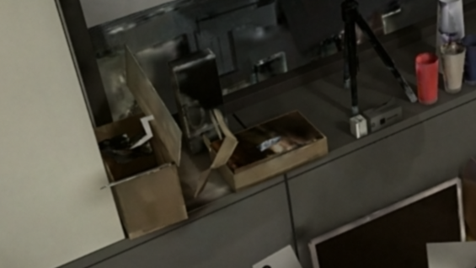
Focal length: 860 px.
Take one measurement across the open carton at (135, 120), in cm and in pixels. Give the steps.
True size ≈ 60.5 cm
Opposite edges: (127, 46), (149, 232)
Size in pixels = √((149 − 127)² + (232 − 46)²) = 187 px
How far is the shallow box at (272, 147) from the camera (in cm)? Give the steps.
True size ≈ 34.4 cm
Opposite edges: (218, 171), (317, 129)
Size in pixels = √((317 − 218)² + (171 − 129)²) = 108 px
Distance from the camera = focal length × true size ÷ size in pixels = 860 × 34.4 ÷ 108 = 273.9 cm
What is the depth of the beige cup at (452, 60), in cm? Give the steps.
True size ≈ 17.9 cm
Opposite edges: (452, 42), (452, 93)
Size in pixels = 93 − 42 = 51 px
Distance from the camera = focal length × true size ÷ size in pixels = 860 × 17.9 ÷ 51 = 301.8 cm
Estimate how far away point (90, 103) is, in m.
2.754
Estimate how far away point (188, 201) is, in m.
2.662
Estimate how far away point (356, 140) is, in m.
2.830
